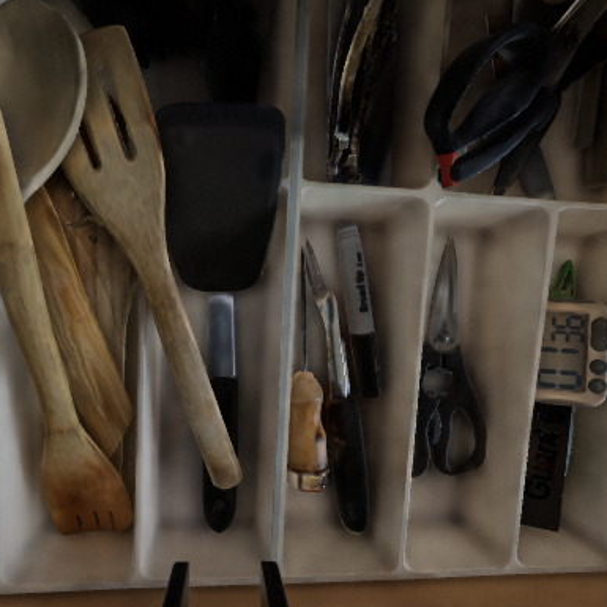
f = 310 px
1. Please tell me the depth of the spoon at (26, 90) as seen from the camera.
5.4 inches
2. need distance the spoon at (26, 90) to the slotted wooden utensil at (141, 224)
3.5 inches
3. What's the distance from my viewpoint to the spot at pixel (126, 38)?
6.2 inches
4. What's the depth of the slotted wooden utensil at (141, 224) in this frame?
6.4 inches
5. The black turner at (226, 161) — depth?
7.3 inches
